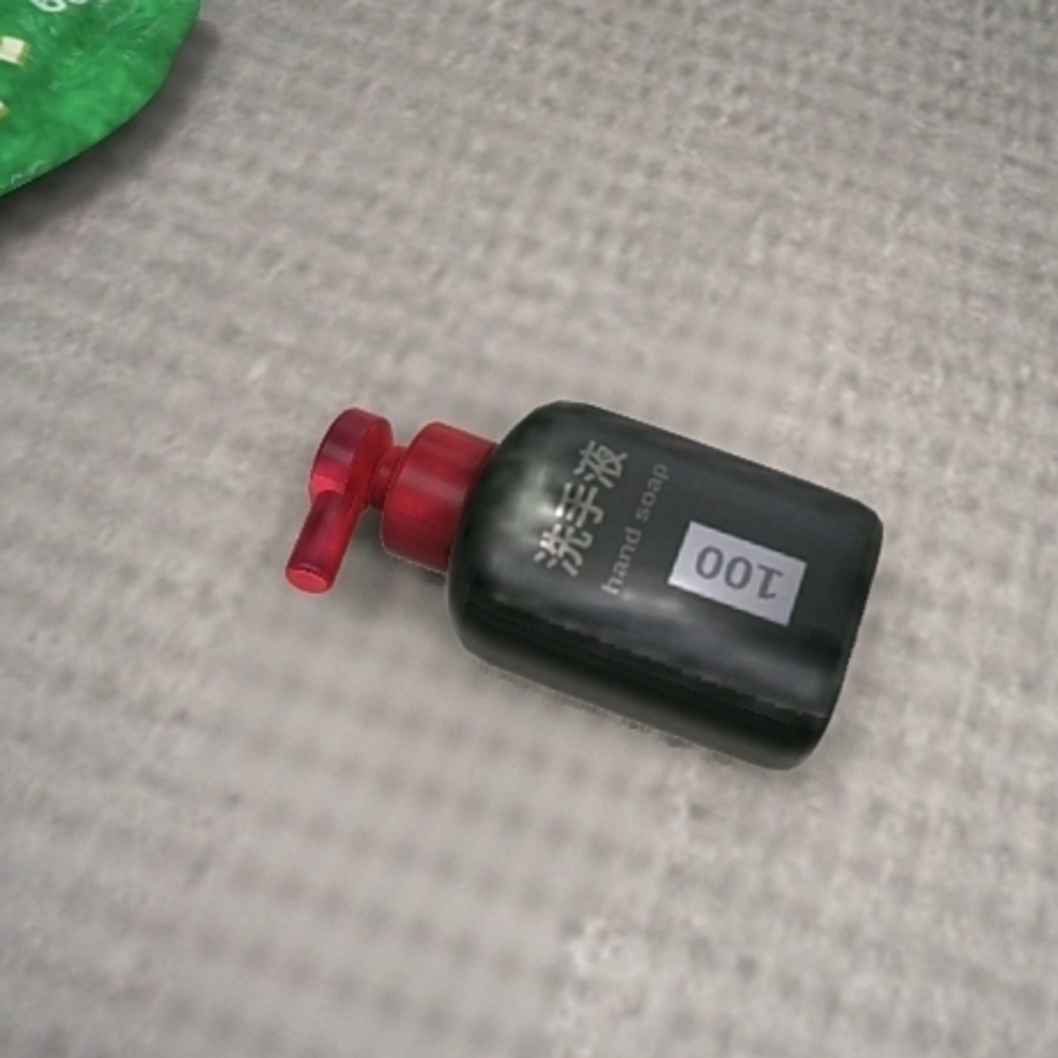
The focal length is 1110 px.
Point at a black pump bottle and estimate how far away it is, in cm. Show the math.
Location: (672, 589)
Endpoints: (315, 457), (852, 649)
Span in pixels = sqrt((852 - 315)**2 + (649 - 457)**2) = 570 px
Physical span ~ 10.0 cm
Distance = focal length * physical span / span in pixels = 1110 * 10.0 / 570 = 19.5 cm
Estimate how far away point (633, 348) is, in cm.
24.9
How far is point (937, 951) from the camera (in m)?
0.20
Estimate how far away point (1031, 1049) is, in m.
0.19
